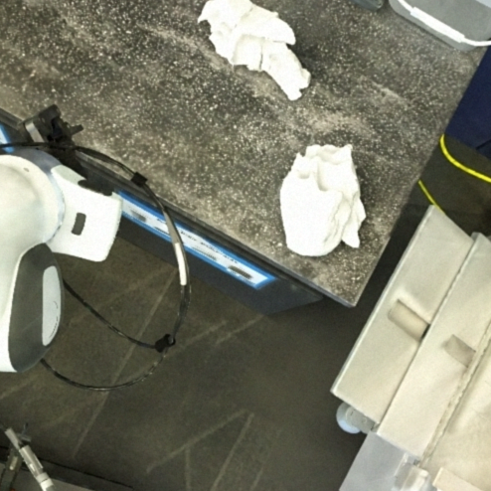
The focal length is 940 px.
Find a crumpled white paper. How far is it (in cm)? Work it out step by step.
Location: (263, 31)
Endpoints: (202, 9), (305, 68)
Apparent size = √((305 - 202)² + (68 - 9)²) = 119 px
Actual size ≈ 15.8 cm
Depth = focal length · actual size / apparent size = 940 · 15.8 / 119 = 124.8 cm
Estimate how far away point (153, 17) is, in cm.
128.1
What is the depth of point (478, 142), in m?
2.241
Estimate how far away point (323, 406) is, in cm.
217.2
